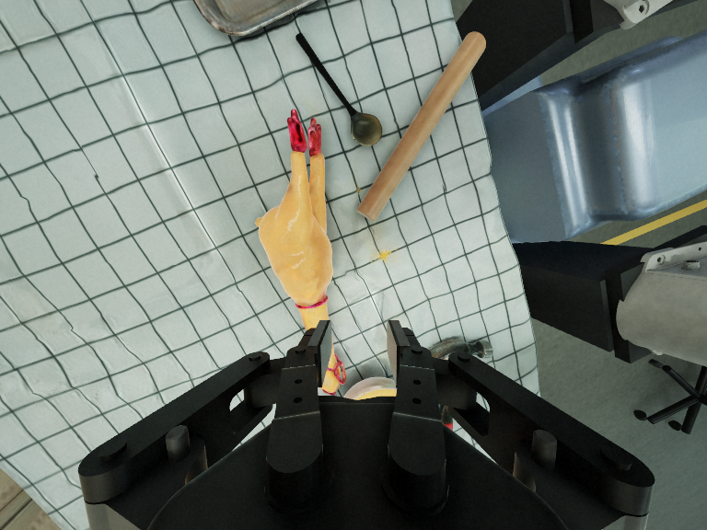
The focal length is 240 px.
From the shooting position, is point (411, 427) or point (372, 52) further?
point (372, 52)

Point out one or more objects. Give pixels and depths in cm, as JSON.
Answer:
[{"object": "orange rubber chicken", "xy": [300, 219], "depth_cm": 22.8}, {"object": "wooden rolling pin", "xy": [439, 97], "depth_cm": 27.6}, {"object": "dark spoon", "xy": [366, 126], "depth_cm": 28.9}]

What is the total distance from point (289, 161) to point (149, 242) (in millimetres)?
182

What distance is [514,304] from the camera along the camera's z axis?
0.366 meters

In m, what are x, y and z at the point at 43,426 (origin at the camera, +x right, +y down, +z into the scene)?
(-0.368, 0.192, 0.289)

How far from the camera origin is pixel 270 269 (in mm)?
302

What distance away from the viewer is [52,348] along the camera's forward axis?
276 mm

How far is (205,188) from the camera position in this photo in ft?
0.897

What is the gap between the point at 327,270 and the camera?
0.272m

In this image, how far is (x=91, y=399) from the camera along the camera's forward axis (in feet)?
0.968

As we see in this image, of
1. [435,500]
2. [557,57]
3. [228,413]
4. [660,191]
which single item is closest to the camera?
[435,500]

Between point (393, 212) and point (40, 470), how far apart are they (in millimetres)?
538

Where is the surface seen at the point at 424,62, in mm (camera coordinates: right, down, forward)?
(85, -241, 289)

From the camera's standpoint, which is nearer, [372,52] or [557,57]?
[372,52]

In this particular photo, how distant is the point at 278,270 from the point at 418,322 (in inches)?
8.37

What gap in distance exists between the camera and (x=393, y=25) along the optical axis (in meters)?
0.276

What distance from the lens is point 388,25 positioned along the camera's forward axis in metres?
0.275

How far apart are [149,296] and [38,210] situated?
132 millimetres
